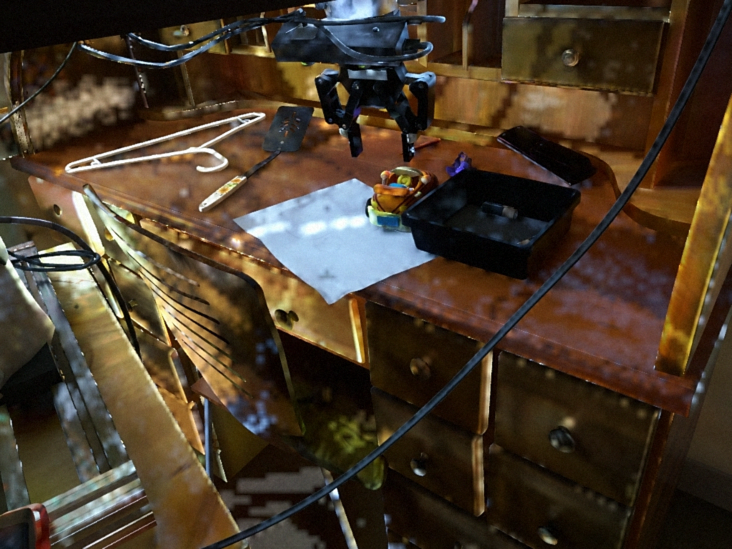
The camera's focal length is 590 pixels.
How far off is the spatula at pixel [277, 140] from whoever took this picture? about 43.8in
Is the drawer at pixel [605, 57] more distant from the camera than 10in? yes
So how far away from us is the black tray at pixel [472, 239] in this picture? about 26.6in
Please determine how far apart the white paper at pixel [346, 246] and the black tray at pixel [472, 239] are. about 7.0in
From this vantage point, how far off is the white paper at pixel [346, 246]? about 30.5in
